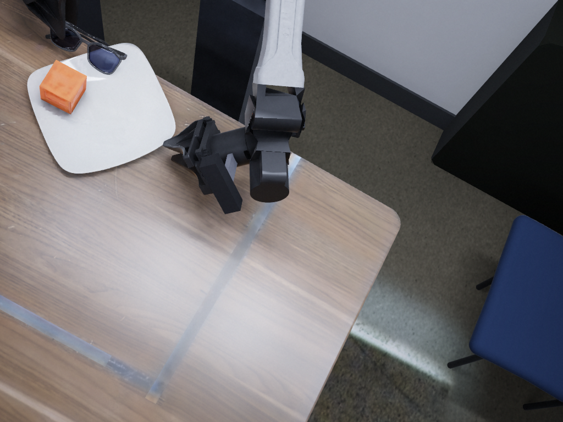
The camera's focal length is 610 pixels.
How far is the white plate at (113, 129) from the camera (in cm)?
100.6
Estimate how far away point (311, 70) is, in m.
2.227
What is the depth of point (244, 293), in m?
0.974
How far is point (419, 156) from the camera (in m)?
2.180
